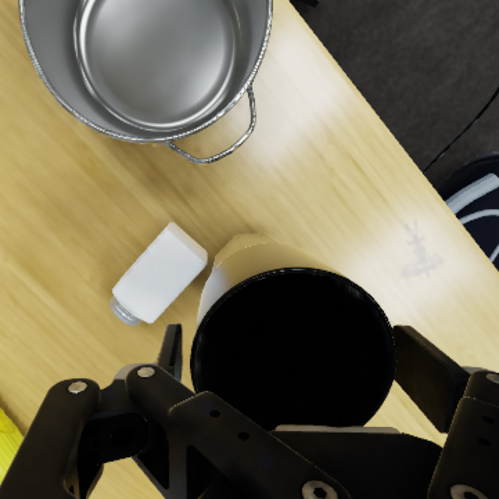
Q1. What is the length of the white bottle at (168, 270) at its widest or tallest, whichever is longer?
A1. About 62 mm.

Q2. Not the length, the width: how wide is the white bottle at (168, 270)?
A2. About 33 mm.

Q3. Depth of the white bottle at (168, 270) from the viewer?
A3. About 228 mm.

